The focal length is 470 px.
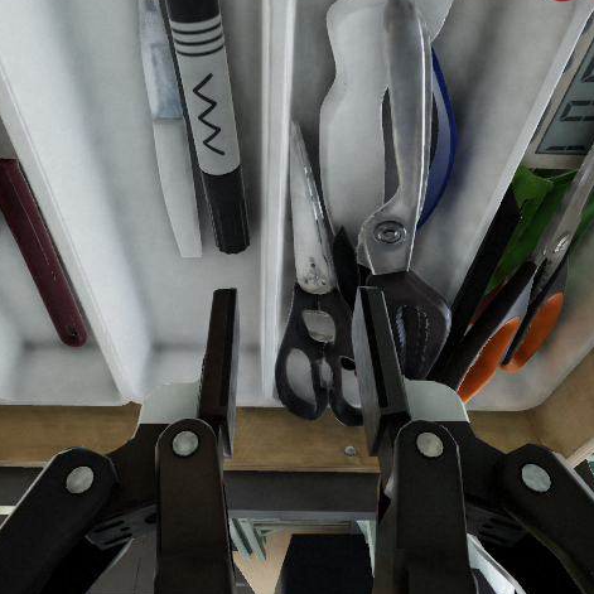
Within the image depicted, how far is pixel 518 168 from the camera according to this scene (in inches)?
8.61

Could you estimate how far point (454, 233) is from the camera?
0.763 ft

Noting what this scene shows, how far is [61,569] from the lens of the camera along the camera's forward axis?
0.10m

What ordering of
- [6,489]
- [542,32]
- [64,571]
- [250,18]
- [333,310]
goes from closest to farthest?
[64,571] → [542,32] → [250,18] → [333,310] → [6,489]

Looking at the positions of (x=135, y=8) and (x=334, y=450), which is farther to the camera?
(x=334, y=450)

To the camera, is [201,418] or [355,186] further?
[355,186]

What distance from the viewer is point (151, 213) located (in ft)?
0.84

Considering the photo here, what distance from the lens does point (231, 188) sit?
0.22 metres

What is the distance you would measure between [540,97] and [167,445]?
16.5 centimetres

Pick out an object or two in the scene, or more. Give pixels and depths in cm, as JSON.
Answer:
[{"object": "white handled paring knife", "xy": [159, 80], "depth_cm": 19.2}, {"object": "black-and-white marker", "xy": [194, 0], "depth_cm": 15.7}, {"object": "black handled scissors", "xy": [394, 231], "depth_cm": 20.9}]

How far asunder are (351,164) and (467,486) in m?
0.15

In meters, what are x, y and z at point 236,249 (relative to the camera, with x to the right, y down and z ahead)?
(-0.033, -0.026, 0.252)

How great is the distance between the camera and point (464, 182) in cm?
21.9

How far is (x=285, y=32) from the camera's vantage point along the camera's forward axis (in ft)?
0.47

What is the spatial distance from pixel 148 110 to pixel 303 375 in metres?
0.21

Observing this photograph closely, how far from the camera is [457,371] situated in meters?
0.27

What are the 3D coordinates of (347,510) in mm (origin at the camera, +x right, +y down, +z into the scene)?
(32, 138, 320)

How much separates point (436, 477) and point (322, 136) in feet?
0.52
